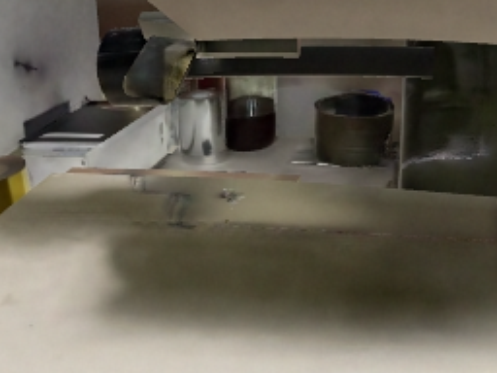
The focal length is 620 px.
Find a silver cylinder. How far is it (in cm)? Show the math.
Pixel: (200, 105)
Edge pixels: (197, 89), (202, 155)
Apparent size = sqrt((202 - 197)**2 + (155 - 89)**2) = 66 px
Physical size ~ 7.7 cm
Distance from the camera = focal length * physical size / apparent size = 620 * 7.7 / 66 = 72.3 cm
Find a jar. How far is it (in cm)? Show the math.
Pixel: (239, 135)
Edge pixels: (225, 113), (275, 113)
Apparent size = 275 - 225 = 50 px
Physical size ~ 5.7 cm
Distance from the camera = focal length * physical size / apparent size = 620 * 5.7 / 50 = 70.7 cm
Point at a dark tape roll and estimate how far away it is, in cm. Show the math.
Pixel: (338, 142)
Edge pixels: (314, 130), (391, 130)
Apparent size = 391 - 314 = 77 px
Physical size ~ 8.3 cm
Distance from the camera = focal length * physical size / apparent size = 620 * 8.3 / 77 = 66.8 cm
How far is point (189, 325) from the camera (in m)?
0.213
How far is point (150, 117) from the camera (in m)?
0.644
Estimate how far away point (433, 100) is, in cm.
40.7
